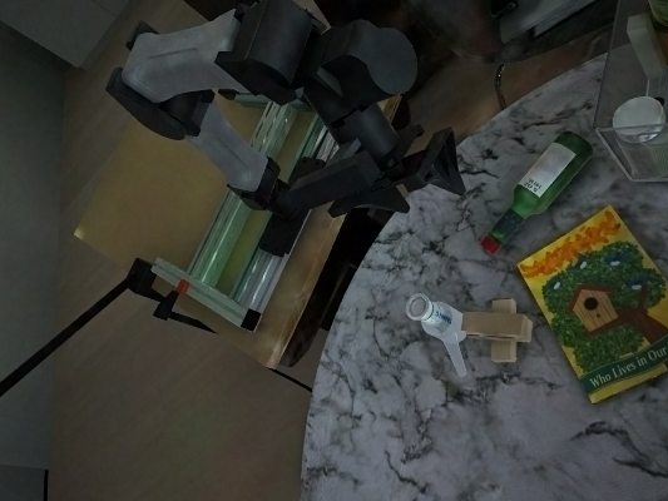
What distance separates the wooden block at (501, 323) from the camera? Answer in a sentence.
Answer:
It's 64 cm away.
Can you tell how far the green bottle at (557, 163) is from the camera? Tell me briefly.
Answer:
About 69 cm from the camera.
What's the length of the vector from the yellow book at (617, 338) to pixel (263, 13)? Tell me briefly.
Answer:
About 50 cm.
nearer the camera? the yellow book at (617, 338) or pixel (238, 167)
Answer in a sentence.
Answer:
The yellow book at (617, 338) sits closer.
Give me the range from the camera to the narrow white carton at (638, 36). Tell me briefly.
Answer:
63 cm, roughly.
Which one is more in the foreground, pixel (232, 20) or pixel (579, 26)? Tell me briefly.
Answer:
Should be pixel (232, 20).
